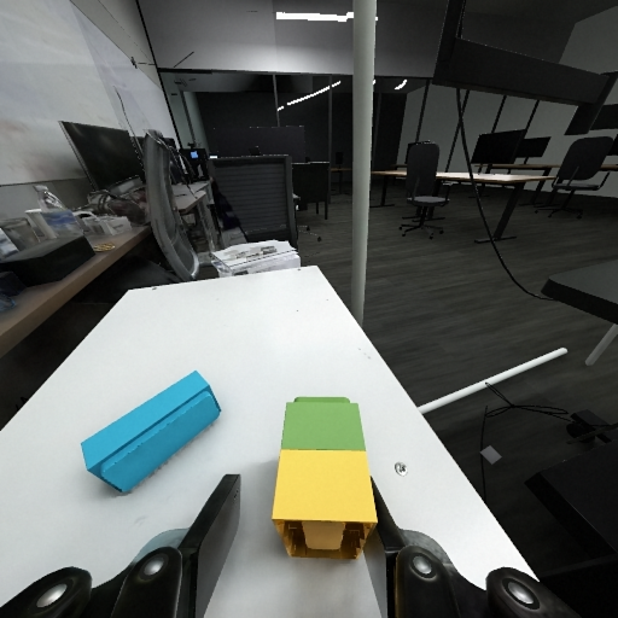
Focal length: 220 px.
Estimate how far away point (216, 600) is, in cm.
9.2
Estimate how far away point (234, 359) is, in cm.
20.5
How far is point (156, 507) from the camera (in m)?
0.118
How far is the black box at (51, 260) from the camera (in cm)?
60.0
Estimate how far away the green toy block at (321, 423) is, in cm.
8.9
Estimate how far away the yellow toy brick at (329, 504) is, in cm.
6.8
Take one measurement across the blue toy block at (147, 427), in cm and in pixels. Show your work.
True size ~ 3.7 cm
Edges: (135, 408), (167, 458)
Apparent size = sqrt((167 - 135)**2 + (458 - 408)**2) = 59 px
